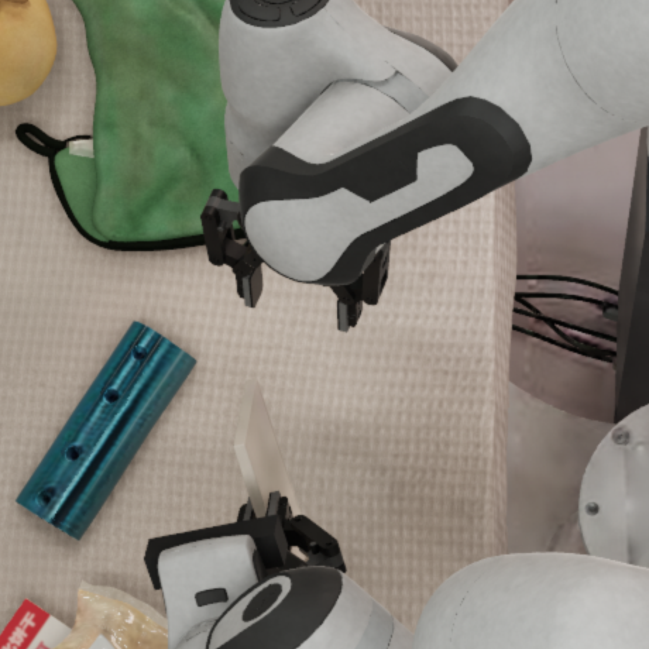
Question: Length of the straight line joining the teal long block at (110, 397) and the cream flat box at (270, 464)? (in m)
Answer: 0.21 m

Question: How far is point (490, 55) from me, looking through this camera? (in m)
Answer: 1.66 m

Question: For the cream flat box at (270, 464) and point (469, 573), how much farther from the camera is the first? (in m)
Answer: 0.51 m

Question: Distance from camera: which is greater, point (174, 639) or point (37, 23)?
Answer: point (37, 23)

Question: Report the depth value at the teal long block at (110, 397). (in m)
Answer: 2.22 m

Question: What's the depth to point (88, 607)? (in m)
Answer: 2.13 m

Question: What's the camera depth reading for point (106, 72)? (in m)
Answer: 2.28 m

